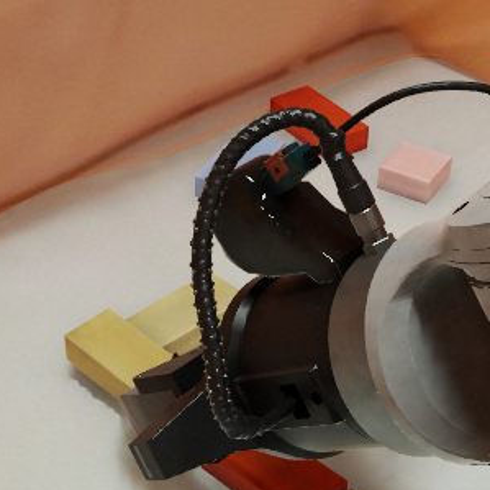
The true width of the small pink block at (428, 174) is 36mm.
